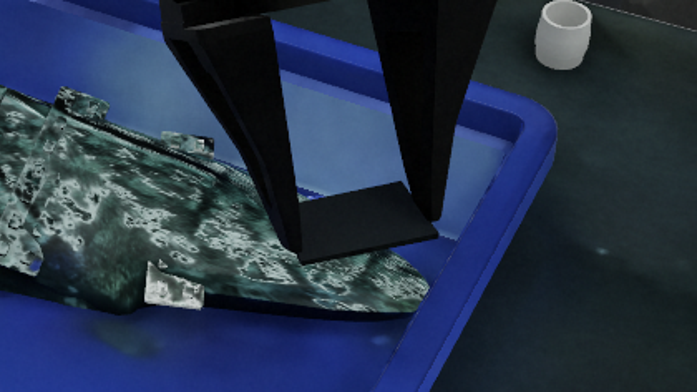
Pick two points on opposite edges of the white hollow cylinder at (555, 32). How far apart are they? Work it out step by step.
Physical size ~ 2.3 cm
Endpoints: (537, 29), (588, 39)
Size in the image = sqrt((588 - 537)**2 + (39 - 29)**2) = 52 px
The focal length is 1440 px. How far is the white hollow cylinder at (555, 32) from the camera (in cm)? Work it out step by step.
Distance from the camera = focal length * physical size / size in the image = 1440 * 2.3 / 52 = 63.7 cm
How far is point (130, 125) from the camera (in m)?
0.622
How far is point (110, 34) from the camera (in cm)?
59.8
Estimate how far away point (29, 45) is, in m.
0.621
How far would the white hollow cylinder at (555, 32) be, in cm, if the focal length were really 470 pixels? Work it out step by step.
Distance from the camera = focal length * physical size / size in the image = 470 * 2.3 / 52 = 20.8 cm
